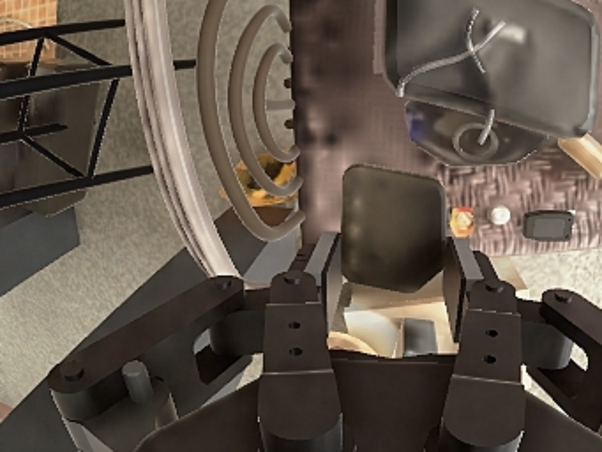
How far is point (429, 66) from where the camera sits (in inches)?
14.66

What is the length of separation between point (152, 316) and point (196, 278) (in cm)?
54.6

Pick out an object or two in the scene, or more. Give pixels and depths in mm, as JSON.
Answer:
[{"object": "amber bottle", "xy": [595, 154], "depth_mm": 402}, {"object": "dark grey gadget", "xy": [562, 223], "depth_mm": 455}, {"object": "dark grey-green case", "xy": [562, 75], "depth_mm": 345}]

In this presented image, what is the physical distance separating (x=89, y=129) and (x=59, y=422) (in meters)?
0.77

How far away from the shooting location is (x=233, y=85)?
14.34 inches

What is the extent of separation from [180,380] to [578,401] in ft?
0.30

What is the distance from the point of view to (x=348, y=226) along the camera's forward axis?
14.8cm

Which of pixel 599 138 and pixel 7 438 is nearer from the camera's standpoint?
pixel 7 438

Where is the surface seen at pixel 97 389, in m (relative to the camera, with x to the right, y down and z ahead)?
(-0.040, 0.032, 0.075)

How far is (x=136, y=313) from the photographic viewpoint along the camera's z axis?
1.750 ft

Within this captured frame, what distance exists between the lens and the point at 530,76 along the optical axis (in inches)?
13.92

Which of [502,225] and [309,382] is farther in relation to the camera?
[502,225]

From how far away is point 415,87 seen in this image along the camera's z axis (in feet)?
1.26

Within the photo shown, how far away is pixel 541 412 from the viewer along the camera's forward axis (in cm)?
6.2

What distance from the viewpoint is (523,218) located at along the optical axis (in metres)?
0.48

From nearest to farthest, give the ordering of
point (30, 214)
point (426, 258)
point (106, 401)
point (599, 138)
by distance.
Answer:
point (106, 401) → point (426, 258) → point (599, 138) → point (30, 214)

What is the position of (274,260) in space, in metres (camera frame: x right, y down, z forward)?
(-0.049, 0.063, 0.794)

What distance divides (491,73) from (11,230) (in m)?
0.99
